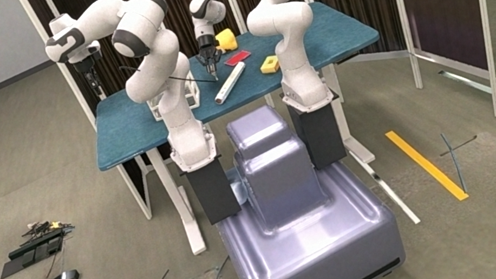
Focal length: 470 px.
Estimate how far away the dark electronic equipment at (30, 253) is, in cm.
276.4
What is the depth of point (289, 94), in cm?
185.9
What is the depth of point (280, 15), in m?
1.708
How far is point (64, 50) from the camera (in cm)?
159.4
